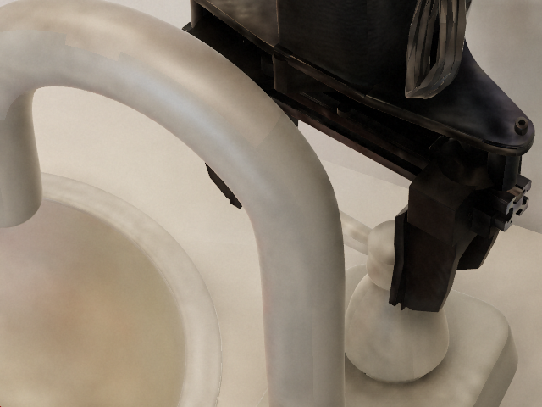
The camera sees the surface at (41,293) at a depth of 0.533 meters.
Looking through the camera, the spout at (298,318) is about 0.354 meters away.
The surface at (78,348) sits 0.529 meters from the camera.
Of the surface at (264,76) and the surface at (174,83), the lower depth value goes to the surface at (174,83).
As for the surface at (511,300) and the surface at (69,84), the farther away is the surface at (511,300).
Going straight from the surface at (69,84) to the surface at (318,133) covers 0.191 meters.
